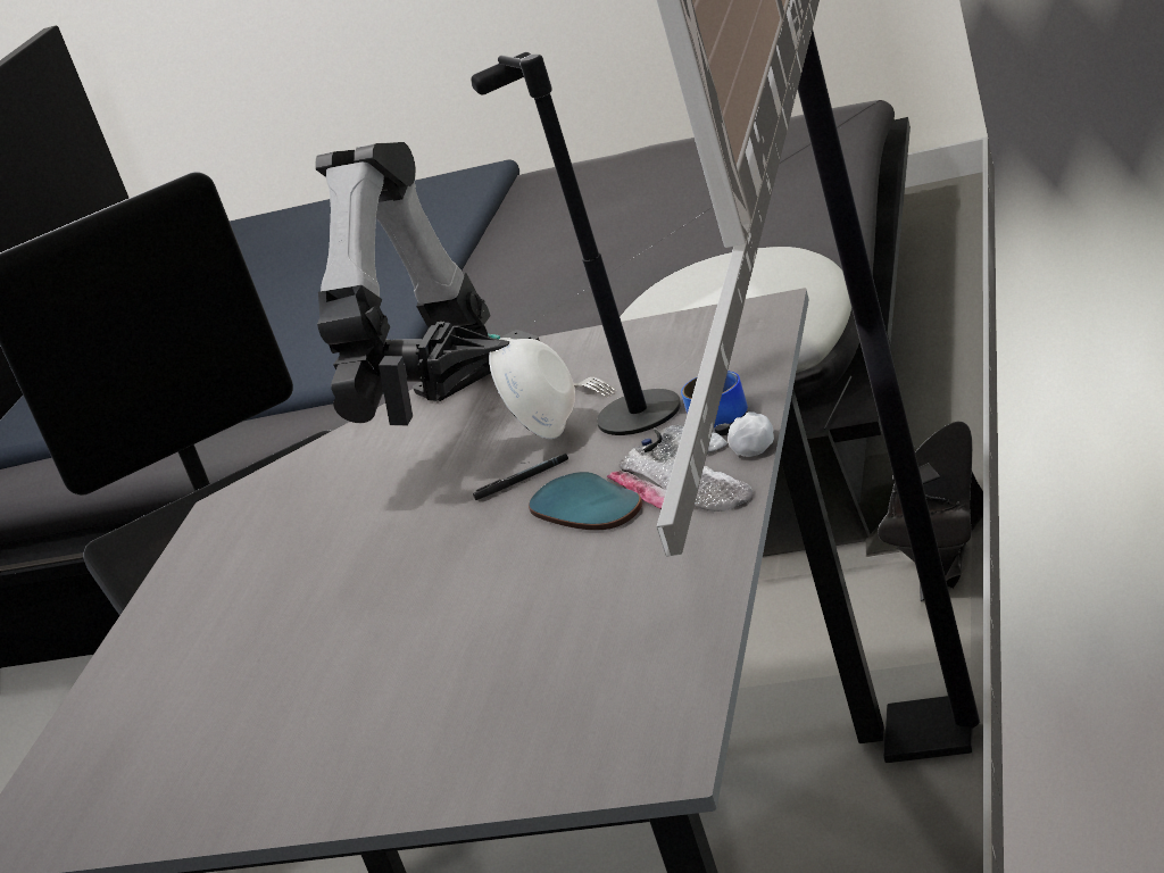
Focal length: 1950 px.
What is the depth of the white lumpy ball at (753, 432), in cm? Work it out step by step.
True span ~ 6.2 cm
Edge pixels: (729, 445), (771, 424)
Apparent span = sqrt((771 - 729)**2 + (445 - 424)**2) = 47 px
Distance from the camera = focal length * true span / apparent span = 1950 * 6.2 / 47 = 257.2 cm
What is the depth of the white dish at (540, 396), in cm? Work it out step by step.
True span ~ 13.2 cm
Edge pixels: (499, 349), (568, 418)
Apparent span = sqrt((568 - 499)**2 + (418 - 349)**2) = 98 px
Distance from the camera = focal length * true span / apparent span = 1950 * 13.2 / 98 = 262.7 cm
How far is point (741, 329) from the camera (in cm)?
281.7
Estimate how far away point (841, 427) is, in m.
3.555
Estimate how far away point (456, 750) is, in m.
2.068
